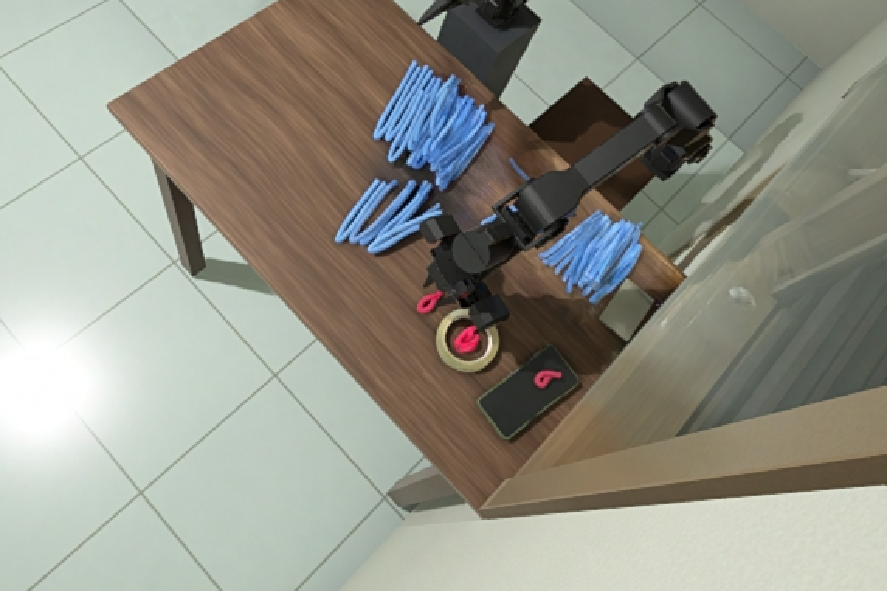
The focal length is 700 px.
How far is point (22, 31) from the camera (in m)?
2.072
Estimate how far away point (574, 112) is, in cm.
174.1
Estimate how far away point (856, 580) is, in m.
0.330
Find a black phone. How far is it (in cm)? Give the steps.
Pixel: (507, 407)
Opposite edges: (512, 372), (542, 411)
Size in the image = sqrt((542 - 512)**2 + (411 - 372)**2) = 49 px
Real size ~ 7.4 cm
Depth = focal length * real size / size in the image = 700 * 7.4 / 49 = 105.7 cm
